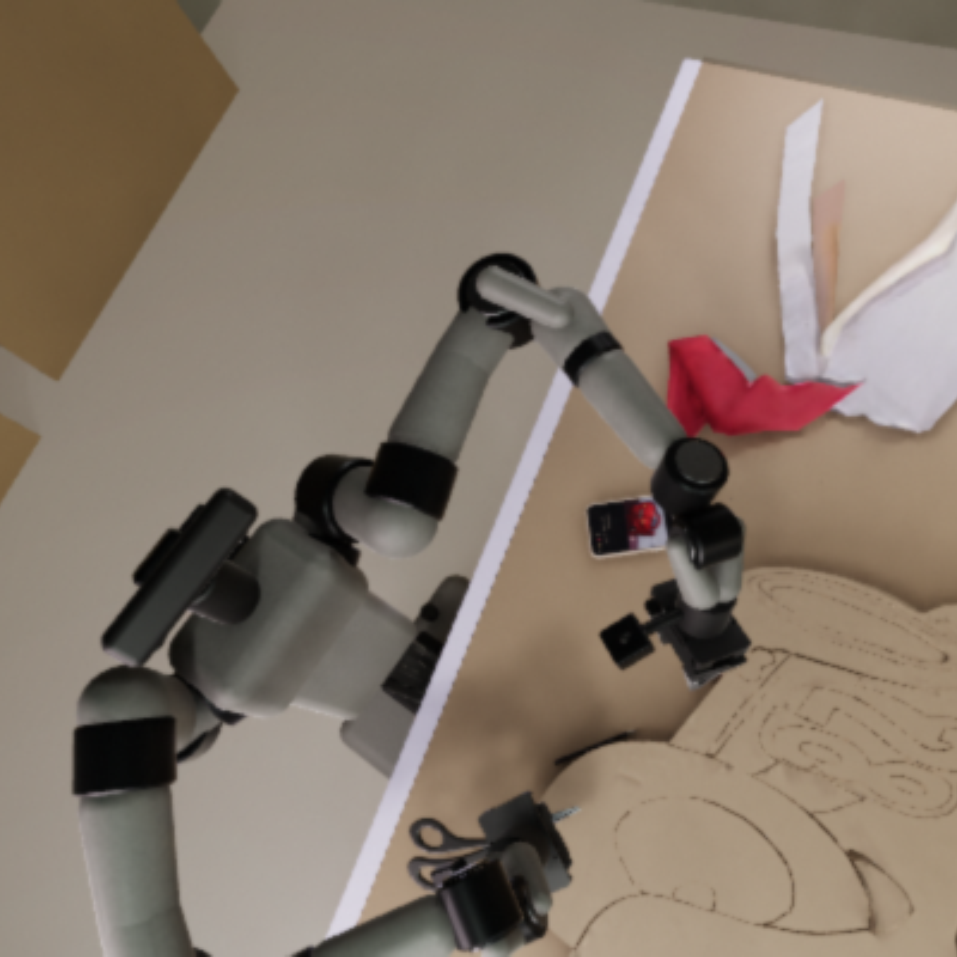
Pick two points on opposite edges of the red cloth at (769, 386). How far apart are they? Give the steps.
Real span ≈ 26.5 cm
Endpoints: (668, 386), (858, 386)
Span in pixels = 858 - 668 = 190 px
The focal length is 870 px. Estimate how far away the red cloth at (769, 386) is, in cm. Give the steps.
Distance = focal length × real span / span in pixels = 870 × 26.5 / 190 = 121.3 cm
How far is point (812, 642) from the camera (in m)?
1.09
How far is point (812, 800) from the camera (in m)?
1.02
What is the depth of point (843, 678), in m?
1.06
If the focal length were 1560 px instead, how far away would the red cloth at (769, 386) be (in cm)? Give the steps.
Distance = focal length × real span / span in pixels = 1560 × 26.5 / 190 = 217.6 cm
